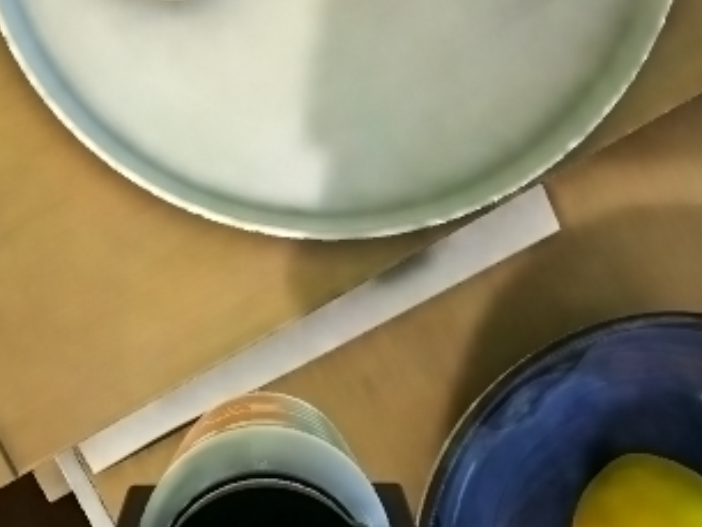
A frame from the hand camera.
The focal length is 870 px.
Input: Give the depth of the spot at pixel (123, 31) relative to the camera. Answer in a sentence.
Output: Looking through the camera, the spot at pixel (123, 31) is about 32.1 cm away.
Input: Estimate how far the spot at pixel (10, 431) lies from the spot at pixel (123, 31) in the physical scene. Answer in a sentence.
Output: In the real scene, the spot at pixel (123, 31) and the spot at pixel (10, 431) are separated by 15.6 cm, point to point.
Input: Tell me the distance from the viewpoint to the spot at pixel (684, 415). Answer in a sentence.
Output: The z-distance from the camera to the spot at pixel (684, 415) is 36.7 cm.
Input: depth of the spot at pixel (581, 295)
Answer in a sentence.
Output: By my estimate, the spot at pixel (581, 295) is 38.2 cm from the camera.
